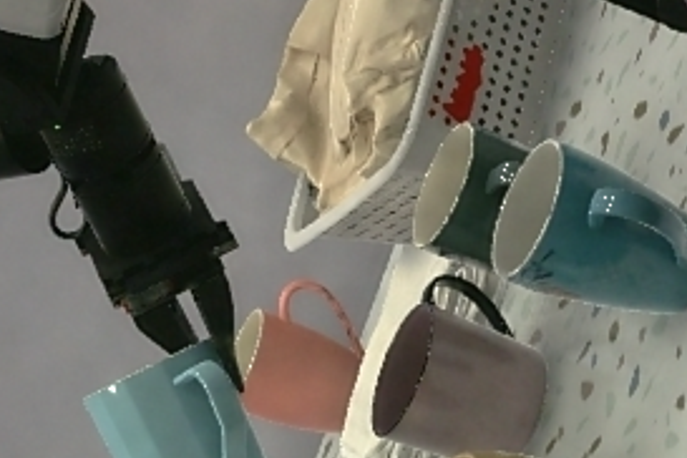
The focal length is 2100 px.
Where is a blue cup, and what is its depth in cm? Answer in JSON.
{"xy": [577, 217], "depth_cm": 111.5}
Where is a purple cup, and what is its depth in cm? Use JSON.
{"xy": [504, 386], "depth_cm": 129.7}
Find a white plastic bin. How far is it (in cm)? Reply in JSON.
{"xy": [403, 162], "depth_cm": 144.2}
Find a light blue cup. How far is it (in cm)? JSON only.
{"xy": [205, 431], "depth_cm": 120.6}
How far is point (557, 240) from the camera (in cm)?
111.5
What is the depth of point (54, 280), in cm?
170.2
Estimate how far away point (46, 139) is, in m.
1.175
